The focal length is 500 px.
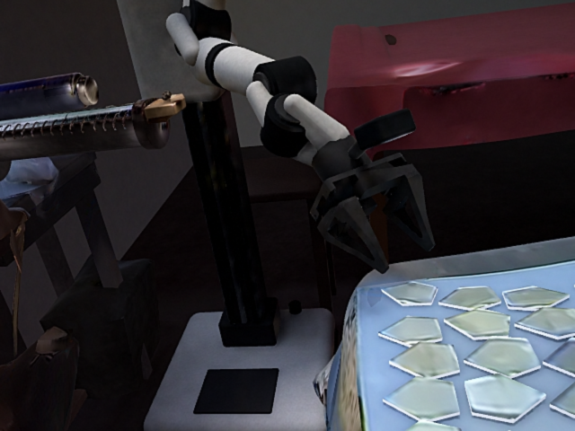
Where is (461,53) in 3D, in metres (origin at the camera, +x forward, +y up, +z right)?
(1.280, 0.413, 0.443)

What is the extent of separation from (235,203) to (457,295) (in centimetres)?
80.0

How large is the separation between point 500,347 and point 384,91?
0.742 meters

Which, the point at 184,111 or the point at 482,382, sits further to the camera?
the point at 184,111

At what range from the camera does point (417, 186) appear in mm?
522

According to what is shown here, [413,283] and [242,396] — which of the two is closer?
[413,283]

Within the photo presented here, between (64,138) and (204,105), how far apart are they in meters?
0.492

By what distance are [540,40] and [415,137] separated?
1.591 ft

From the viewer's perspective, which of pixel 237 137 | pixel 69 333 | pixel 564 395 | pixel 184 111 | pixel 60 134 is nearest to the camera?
pixel 564 395

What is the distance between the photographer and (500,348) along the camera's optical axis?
426mm

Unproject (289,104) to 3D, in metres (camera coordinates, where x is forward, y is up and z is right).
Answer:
(0.533, 0.118, 0.002)

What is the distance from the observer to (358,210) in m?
0.489

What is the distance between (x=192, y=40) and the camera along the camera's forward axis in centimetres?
74.0

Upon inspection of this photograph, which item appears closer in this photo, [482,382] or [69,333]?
[482,382]

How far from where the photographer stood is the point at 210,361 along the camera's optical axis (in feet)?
4.644

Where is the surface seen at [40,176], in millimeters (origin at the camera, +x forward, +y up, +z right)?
(1096, 85, -538)

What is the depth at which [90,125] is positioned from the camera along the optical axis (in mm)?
679

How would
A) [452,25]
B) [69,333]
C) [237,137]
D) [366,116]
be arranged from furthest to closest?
[452,25] → [237,137] → [366,116] → [69,333]

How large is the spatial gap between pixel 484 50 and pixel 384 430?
3.760 ft

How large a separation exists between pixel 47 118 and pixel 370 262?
1.645 feet

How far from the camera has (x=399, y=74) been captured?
115.7 centimetres

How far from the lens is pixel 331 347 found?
1441 millimetres

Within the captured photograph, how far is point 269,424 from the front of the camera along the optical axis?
1205 mm
